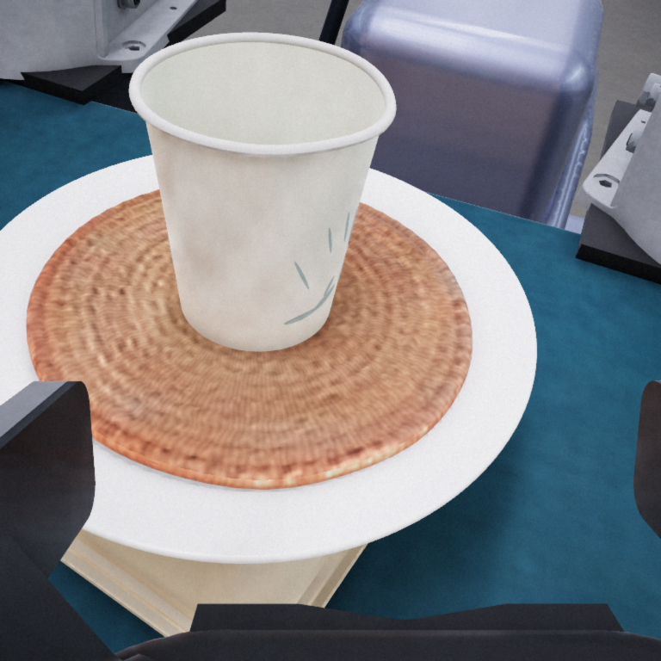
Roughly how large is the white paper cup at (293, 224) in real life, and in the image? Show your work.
Actual span ≈ 9.8 cm
Endpoints: (246, 32), (319, 329)
Span in the image = √((319 - 246)² + (329 - 32)²) = 306 px
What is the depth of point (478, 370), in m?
0.257
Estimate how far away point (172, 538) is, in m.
0.196
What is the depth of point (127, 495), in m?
0.207
